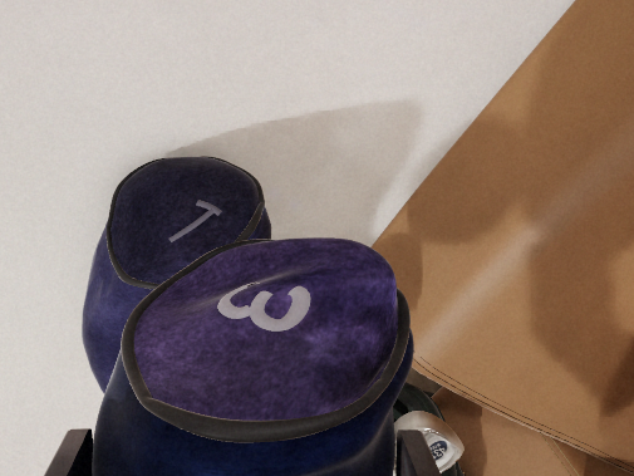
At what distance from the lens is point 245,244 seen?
212mm

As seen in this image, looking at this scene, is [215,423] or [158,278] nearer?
[215,423]

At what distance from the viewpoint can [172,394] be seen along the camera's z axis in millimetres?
146

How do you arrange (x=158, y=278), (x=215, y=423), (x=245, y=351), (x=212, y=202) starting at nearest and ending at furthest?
(x=215, y=423) → (x=245, y=351) → (x=158, y=278) → (x=212, y=202)

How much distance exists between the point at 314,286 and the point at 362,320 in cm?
1.9

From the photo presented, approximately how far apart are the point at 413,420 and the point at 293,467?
15.12 inches

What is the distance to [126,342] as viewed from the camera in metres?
0.173

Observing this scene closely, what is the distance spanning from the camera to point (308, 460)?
0.135 meters

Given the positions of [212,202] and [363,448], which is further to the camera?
[212,202]

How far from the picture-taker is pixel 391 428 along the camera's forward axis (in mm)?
175

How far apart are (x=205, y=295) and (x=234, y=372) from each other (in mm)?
50

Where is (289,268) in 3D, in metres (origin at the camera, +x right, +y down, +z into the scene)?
(-0.008, 0.009, 0.193)

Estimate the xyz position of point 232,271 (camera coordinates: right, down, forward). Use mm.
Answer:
(-27, 11, 204)

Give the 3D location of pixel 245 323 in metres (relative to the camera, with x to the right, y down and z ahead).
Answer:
(-0.019, 0.023, 0.171)

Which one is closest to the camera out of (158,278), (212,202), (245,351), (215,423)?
(215,423)

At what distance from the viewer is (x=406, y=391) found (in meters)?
0.621

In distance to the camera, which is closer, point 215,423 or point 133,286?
point 215,423

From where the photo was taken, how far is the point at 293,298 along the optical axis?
0.176 meters

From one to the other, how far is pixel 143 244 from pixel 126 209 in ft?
0.117

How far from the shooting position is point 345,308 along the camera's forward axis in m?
0.171

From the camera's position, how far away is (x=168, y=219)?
0.359 metres

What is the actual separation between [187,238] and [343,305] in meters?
0.194

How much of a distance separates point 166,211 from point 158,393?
0.226 m
